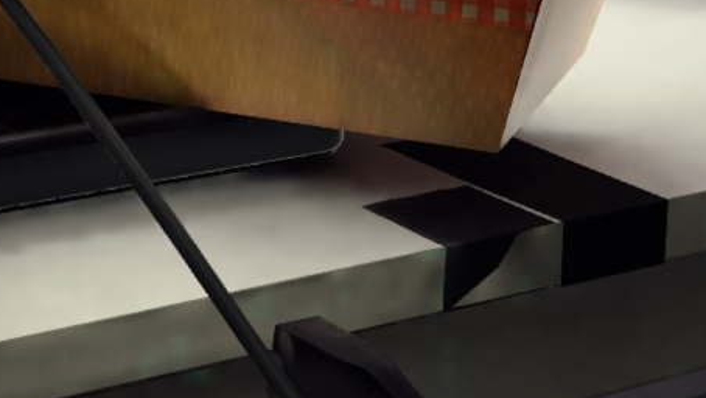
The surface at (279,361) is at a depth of 103.4 cm.
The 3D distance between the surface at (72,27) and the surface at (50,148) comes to 5.7 cm.
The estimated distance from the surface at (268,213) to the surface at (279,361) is 5.8 cm.
